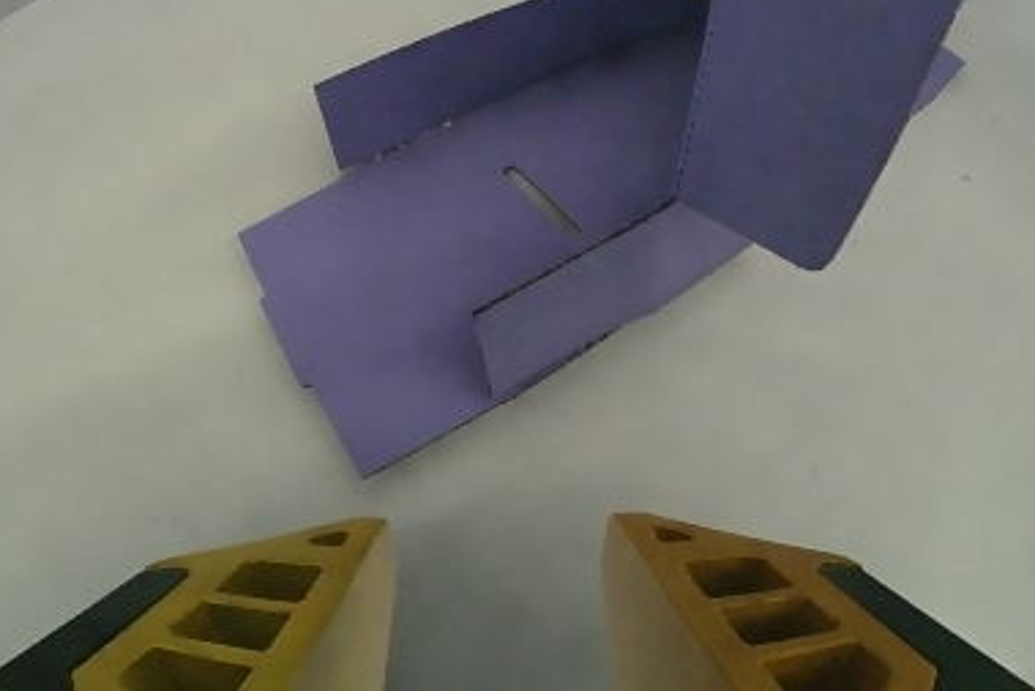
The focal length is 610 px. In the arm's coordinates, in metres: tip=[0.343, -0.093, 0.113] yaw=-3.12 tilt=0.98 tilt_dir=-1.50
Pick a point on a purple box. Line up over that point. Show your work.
Purple box: at (443, 301)
Going straight down, the gripper lands at: (512, 579)
Error right in the picture ≈ -0.017 m
Error up in the picture ≈ 0.073 m
Picture right, in the arm's axes = (cos(yaw), sin(yaw)) = (cos(-3.12), sin(-3.12)) = (-1.000, -0.022)
Picture up, in the arm's axes = (-sin(yaw), cos(yaw)) = (0.022, -1.000)
Move = error right * picture right + error up * picture up = -0.017 * (-1.000, -0.022) + 0.073 * (0.022, -1.000) = (0.019, -0.073) m
New position = tip + move = (0.343, -0.093) + (0.019, -0.073) = (0.362, -0.166) m
Distance to move = sqrt(0.019^2 + (-0.073)^2) = 0.075 m
Already lined up (within 0.02 m)? 0.075 >= 0.02, so no
